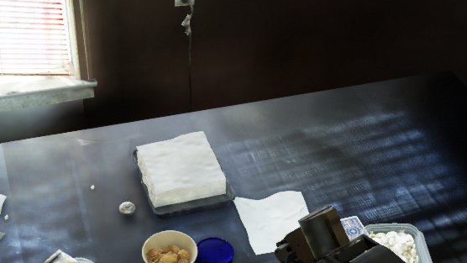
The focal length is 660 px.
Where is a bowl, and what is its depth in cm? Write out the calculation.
Location: (172, 238)
Endpoints: (142, 256), (197, 256)
Apparent span = 197 - 142 = 55 px
Actual span ~ 11.3 cm
Distance from the camera = focal length * actual span / apparent span = 660 * 11.3 / 55 = 135.6 cm
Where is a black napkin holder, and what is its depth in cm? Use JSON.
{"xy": [165, 213], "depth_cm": 149.7}
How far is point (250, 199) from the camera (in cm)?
159.3
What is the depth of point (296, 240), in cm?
102.6
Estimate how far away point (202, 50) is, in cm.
237.2
